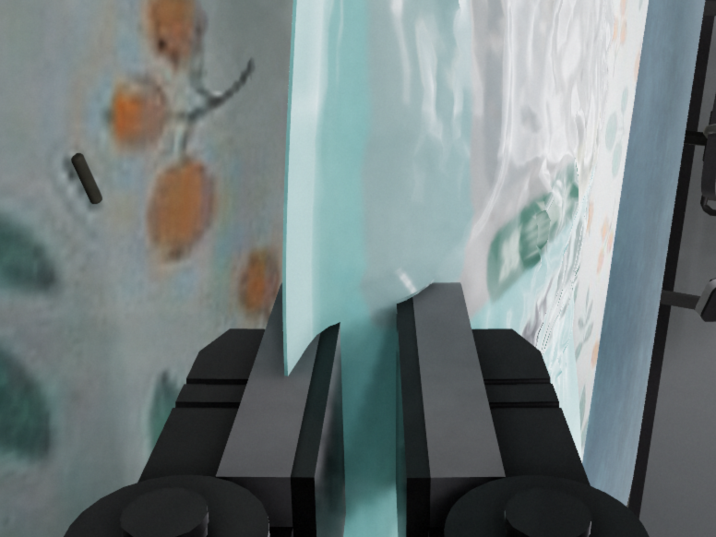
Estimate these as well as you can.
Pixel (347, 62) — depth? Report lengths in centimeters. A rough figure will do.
8 centimetres

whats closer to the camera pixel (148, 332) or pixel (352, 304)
pixel (352, 304)

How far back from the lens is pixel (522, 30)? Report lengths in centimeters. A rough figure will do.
10 centimetres

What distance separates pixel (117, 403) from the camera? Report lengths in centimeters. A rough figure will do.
24 centimetres

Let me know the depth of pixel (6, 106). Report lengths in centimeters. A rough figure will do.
19 centimetres

